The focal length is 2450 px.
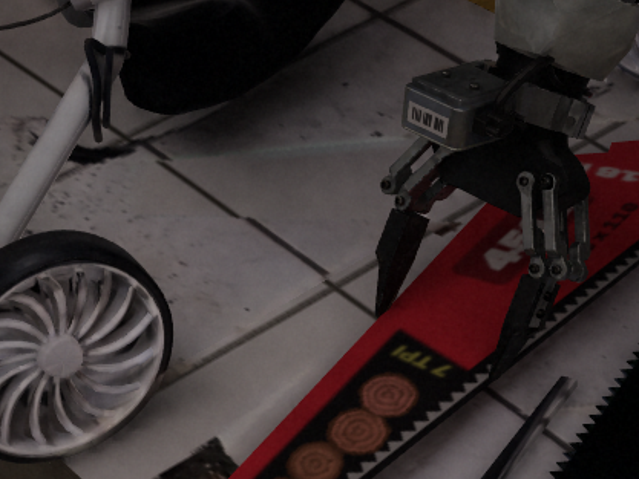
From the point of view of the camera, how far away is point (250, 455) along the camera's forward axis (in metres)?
1.254

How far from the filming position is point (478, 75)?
1255mm

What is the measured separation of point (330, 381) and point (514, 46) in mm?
202

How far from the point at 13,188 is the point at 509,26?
280 millimetres

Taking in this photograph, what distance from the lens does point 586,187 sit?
127.7 cm

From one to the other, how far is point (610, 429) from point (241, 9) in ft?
1.105

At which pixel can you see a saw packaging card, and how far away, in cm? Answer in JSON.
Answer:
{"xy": [402, 349], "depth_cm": 131.4}

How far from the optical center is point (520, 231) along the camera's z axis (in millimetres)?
1391

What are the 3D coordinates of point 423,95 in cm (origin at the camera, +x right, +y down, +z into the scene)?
(5.2, -7.3, 123.5)

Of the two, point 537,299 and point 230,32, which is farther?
point 230,32

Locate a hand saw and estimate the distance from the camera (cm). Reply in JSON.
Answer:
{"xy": [635, 476], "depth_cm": 124.4}

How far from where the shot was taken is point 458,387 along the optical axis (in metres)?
1.287

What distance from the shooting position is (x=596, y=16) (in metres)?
1.240

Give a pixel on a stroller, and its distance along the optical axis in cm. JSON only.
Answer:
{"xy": [69, 311], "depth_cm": 125.8}

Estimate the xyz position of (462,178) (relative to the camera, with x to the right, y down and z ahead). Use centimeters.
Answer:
(7.5, -3.2, 129.9)

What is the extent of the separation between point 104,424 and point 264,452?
0.093 m

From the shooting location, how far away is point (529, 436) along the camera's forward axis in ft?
4.189

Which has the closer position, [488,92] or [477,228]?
[488,92]

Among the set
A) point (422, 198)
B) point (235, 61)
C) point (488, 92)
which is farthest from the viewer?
point (235, 61)

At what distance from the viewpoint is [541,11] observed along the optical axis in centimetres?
123.3
